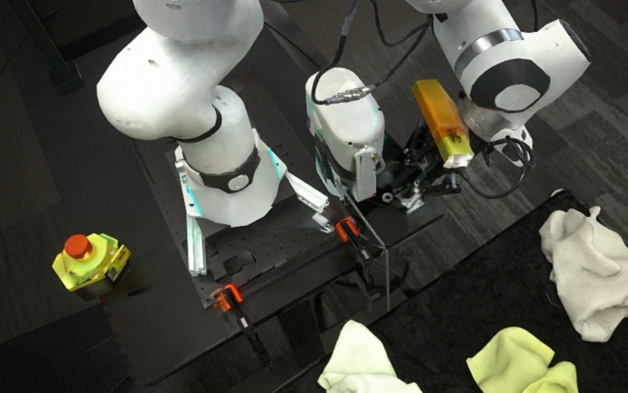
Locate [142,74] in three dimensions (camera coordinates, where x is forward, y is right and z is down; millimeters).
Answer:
(706, -197, -141)

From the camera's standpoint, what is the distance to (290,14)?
2.619m

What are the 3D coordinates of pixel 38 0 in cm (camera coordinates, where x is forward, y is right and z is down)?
(143.9, -64.6, -45.9)

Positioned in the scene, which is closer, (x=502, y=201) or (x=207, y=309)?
(x=207, y=309)

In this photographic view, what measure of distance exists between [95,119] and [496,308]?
0.880 m

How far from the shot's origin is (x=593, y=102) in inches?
86.85

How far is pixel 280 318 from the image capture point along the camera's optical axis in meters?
1.372

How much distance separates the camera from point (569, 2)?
247.7 centimetres

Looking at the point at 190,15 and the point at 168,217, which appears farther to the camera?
the point at 168,217

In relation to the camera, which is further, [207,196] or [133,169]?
[133,169]

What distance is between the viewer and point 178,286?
1053 mm

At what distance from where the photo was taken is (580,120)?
7.123 feet

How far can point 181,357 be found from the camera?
3.231 feet

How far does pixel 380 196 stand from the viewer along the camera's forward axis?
110.2cm

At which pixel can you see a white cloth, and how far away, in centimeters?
[571,234], 91.2 centimeters

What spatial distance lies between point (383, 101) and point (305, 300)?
1144 millimetres

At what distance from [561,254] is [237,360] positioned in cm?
119.0

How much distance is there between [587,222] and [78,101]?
3.371 feet

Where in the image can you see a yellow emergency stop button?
(100, 275)
